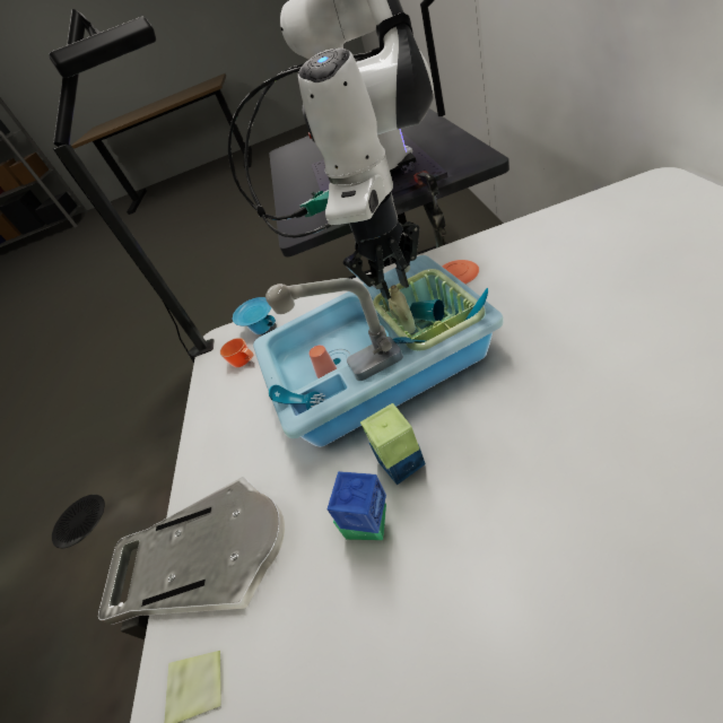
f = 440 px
Tell me the distance from the viewpoint to pixel (470,411).
(A) 1.155 meters
(B) 0.696 meters
Answer:
(B) 0.696 meters
Tell me the distance from the viewpoint to the grey toy faucet at (380,351).
(A) 7.040 meters
(B) 3.232 meters
(C) 0.681 meters
(D) 1.484 meters
Answer:
(C) 0.681 meters
Tell me the distance from the viewpoint to the yellow green dish basket at (435,333).
(A) 1.454 meters
(B) 0.716 meters
Answer:
(B) 0.716 meters
Tell me the distance from the viewpoint to the blue utensil at (286,398).
(A) 0.694 meters
(B) 1.304 meters
Answer:
(A) 0.694 meters
Tell me the distance from the viewpoint to the lime green building block at (388,425).
(A) 0.594 meters
(B) 3.421 meters
(C) 1.064 meters
(D) 1.908 meters
Answer:
(A) 0.594 meters
Tell me the distance from the viewpoint to pixel (427,510).
(A) 0.287 meters
(B) 0.602 meters
Answer:
(B) 0.602 meters
